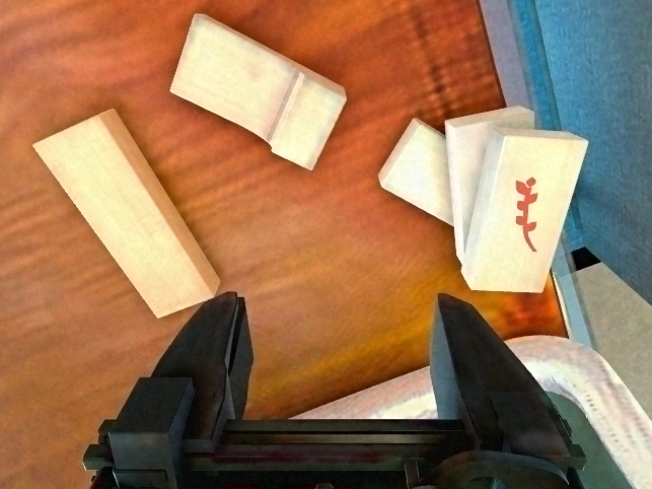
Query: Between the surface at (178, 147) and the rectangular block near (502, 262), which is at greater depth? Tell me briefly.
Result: The more distant is the surface at (178, 147).
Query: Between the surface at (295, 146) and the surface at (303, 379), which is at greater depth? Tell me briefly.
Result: The more distant is the surface at (303, 379).
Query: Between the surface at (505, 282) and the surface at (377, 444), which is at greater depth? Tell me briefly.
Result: The more distant is the surface at (505, 282).
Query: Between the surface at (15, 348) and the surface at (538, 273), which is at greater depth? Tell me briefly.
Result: The more distant is the surface at (15, 348).
